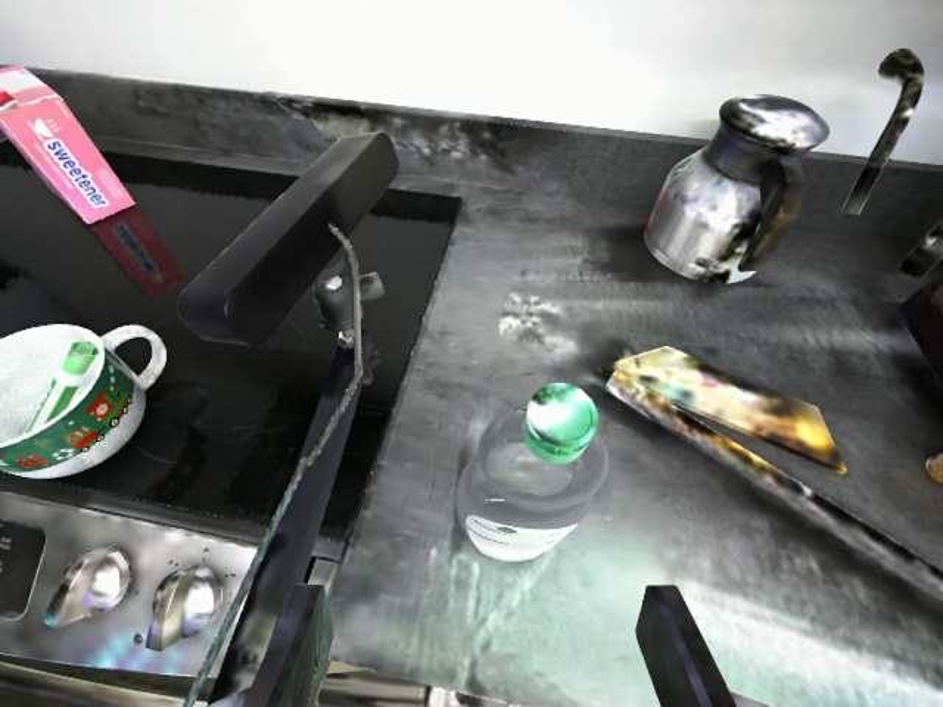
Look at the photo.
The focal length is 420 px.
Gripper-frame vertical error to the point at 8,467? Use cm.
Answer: 10.2 down
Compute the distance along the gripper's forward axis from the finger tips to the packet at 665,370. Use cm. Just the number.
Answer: 32.2
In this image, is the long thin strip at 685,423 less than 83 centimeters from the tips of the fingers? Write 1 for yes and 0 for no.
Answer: 1
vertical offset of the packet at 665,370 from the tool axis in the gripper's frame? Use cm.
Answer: 8.5 down
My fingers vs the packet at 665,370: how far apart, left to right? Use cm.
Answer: 20.7 right
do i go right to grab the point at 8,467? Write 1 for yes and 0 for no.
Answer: 0
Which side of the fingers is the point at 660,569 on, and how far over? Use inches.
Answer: 6.2 right
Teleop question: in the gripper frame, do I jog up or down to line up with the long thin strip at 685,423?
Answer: down
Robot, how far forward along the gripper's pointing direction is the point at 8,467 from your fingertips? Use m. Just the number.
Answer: 0.177
